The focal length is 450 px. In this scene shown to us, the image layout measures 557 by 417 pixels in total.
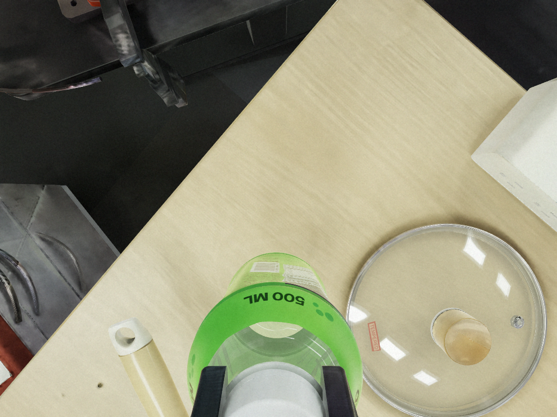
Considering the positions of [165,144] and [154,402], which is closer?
[154,402]

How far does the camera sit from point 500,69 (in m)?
0.382

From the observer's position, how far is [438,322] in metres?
0.354

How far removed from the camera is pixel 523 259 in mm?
375

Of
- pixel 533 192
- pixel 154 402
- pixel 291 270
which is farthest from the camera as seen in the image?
pixel 533 192

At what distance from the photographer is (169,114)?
1.129m

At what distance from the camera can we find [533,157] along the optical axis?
32.8cm

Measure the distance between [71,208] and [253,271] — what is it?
964mm

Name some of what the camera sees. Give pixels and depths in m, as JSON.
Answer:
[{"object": "white saucepan", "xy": [135, 353], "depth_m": 0.303}, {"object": "glass pan lid", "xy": [466, 359], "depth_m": 0.333}]

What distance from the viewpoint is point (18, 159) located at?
1.137 metres

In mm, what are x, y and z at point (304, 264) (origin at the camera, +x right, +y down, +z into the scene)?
(16, 34, 274)

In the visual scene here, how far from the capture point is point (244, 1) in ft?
1.333

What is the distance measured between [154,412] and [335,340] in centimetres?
21.3

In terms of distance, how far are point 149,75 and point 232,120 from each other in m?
0.741

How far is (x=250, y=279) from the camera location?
7.56 inches

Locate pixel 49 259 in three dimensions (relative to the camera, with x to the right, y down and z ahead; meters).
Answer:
(-0.426, 0.095, 0.831)

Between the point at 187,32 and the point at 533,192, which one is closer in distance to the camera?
the point at 533,192

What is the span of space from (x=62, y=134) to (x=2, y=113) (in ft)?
0.529
